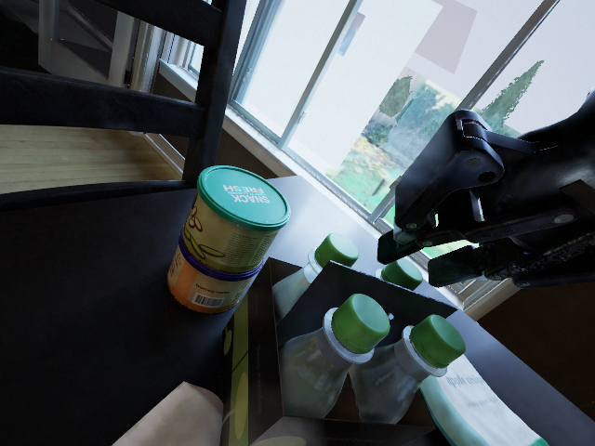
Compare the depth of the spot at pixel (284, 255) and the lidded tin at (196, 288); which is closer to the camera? The lidded tin at (196, 288)
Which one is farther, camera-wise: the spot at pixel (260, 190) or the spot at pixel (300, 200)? The spot at pixel (300, 200)
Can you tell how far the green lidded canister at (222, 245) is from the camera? Roughly 23.0 centimetres
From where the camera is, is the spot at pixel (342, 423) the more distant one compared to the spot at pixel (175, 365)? No
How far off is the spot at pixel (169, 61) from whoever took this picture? Roughly 168.6 centimetres
